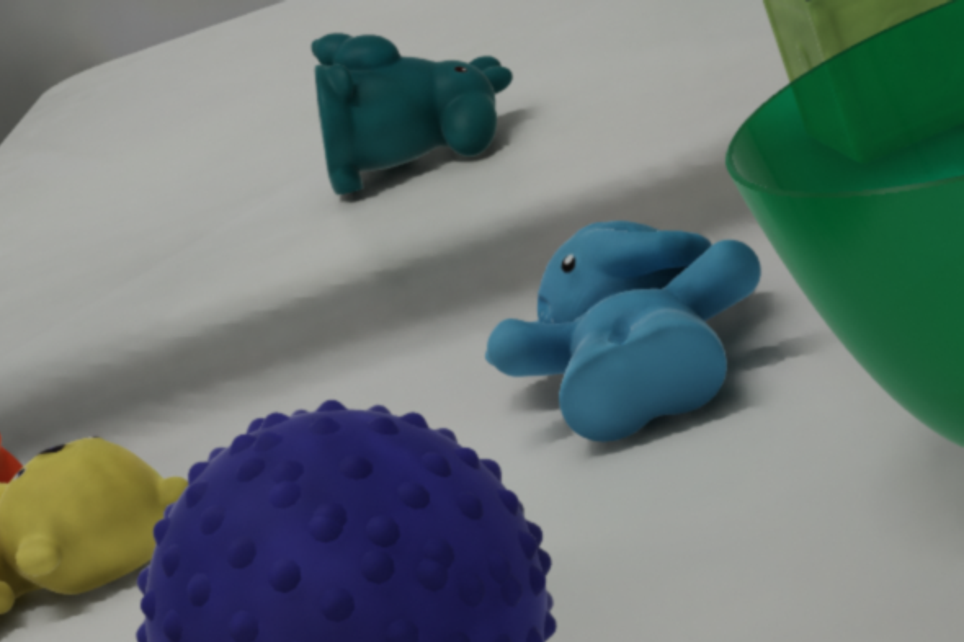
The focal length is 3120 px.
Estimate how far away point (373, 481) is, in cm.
60.6
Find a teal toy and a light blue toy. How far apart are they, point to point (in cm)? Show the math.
Teal toy: at (368, 103), depth ≈ 112.3 cm
Light blue toy: at (613, 275), depth ≈ 82.9 cm
Gap across the image ≈ 10.2 cm
Depth gap = 112.3 − 82.9 = 29.4 cm
Total distance = √(gap across the image² + depth gap²) = √(10.2² + 29.4²) = 31.1 cm
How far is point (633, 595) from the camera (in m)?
0.70
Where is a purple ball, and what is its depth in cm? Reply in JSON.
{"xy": [255, 597], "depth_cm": 59.9}
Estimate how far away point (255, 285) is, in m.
1.07
